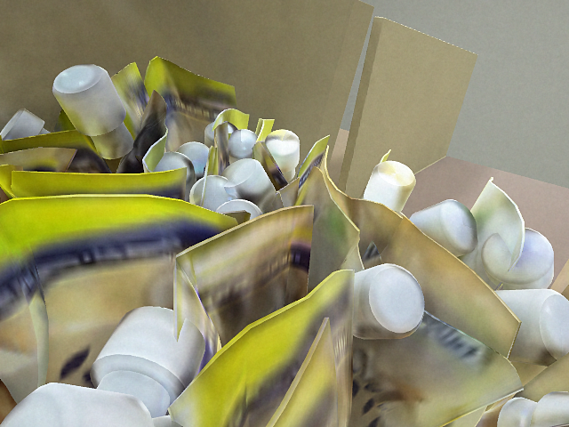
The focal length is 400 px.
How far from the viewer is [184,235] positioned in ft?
0.435

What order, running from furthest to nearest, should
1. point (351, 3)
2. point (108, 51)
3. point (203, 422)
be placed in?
point (351, 3) > point (108, 51) > point (203, 422)

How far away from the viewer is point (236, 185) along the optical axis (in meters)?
0.188

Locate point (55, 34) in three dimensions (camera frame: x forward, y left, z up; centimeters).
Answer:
(22.9, 13.1, 10.3)

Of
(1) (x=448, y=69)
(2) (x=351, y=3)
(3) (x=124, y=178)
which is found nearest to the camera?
(3) (x=124, y=178)

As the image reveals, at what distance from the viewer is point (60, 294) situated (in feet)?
0.422

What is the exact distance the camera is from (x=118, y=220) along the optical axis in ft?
0.398

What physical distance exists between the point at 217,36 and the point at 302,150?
232 millimetres

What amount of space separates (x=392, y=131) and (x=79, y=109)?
68.4 cm

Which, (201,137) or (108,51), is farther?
(201,137)

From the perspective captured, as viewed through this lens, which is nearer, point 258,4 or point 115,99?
point 115,99

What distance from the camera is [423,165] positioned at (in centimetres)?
109.3

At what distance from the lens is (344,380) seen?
125 mm

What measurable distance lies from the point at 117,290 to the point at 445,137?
123.8 cm

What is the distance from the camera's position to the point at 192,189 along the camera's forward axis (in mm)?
190

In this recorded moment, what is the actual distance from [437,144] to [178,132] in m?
1.027

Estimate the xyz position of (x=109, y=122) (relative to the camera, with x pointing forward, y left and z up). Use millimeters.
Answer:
(178, 78, 41)

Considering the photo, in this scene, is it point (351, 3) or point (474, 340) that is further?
point (351, 3)

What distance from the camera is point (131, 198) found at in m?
0.117

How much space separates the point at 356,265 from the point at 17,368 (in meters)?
0.121

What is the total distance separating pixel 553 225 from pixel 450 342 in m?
0.860

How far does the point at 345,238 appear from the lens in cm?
14.8

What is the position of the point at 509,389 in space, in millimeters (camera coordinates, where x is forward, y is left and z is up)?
(109, -62, -48)
